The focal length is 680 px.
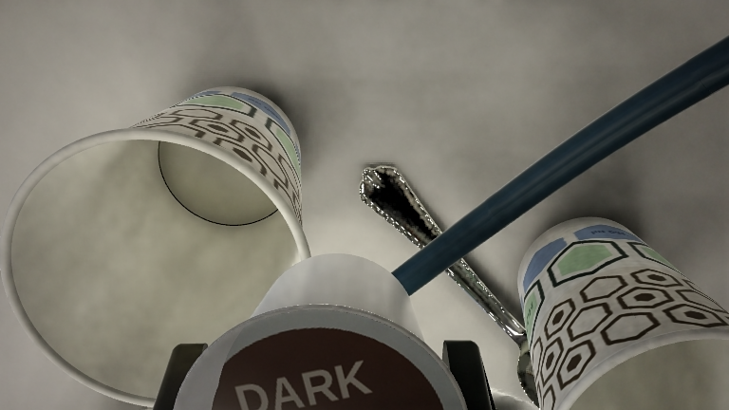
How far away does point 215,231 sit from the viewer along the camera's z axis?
0.296 m

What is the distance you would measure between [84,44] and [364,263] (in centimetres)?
19.4

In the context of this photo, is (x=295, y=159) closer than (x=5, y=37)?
Yes

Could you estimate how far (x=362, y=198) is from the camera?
0.303 m

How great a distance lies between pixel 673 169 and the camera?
0.985 feet

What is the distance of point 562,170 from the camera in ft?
0.488

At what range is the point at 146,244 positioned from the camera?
0.264m

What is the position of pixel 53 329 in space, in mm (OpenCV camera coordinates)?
(-94, 38, 205)

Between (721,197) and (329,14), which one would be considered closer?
(329,14)

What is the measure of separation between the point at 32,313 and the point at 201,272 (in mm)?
76

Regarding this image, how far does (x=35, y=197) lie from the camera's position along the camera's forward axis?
0.623 ft

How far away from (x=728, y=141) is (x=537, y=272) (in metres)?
0.102

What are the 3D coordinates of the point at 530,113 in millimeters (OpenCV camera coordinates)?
(71, -39, 291)

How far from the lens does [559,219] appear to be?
1.016 feet

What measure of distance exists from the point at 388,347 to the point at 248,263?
0.171 meters

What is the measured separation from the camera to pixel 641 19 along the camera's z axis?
0.276 m

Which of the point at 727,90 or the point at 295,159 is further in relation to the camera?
the point at 727,90
